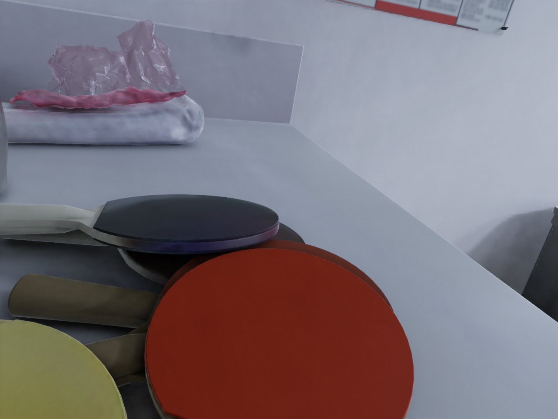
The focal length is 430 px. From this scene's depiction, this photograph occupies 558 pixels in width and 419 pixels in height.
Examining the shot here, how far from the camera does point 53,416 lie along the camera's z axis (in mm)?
183

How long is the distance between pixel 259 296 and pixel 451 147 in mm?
975

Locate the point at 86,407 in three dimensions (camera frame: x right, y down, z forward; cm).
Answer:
(-8.3, 8.6, 18.7)

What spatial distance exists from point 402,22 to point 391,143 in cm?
26.5

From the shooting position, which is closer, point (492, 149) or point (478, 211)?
point (492, 149)

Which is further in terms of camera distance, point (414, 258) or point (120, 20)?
point (120, 20)

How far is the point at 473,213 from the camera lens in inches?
48.92

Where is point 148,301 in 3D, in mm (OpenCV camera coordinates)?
(-85, 60, 280)

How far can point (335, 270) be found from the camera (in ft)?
0.98

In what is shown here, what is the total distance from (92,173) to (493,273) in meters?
1.31

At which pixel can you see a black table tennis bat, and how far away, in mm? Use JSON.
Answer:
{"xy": [182, 212], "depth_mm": 356}

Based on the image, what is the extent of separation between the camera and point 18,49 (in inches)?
26.78

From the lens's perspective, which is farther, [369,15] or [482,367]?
[369,15]

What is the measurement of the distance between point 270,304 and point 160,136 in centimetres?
42.5

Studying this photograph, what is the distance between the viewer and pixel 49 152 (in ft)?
1.78

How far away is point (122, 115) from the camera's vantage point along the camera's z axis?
1.950 feet

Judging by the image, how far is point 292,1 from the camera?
80.5 cm

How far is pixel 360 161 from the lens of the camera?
1.02 metres
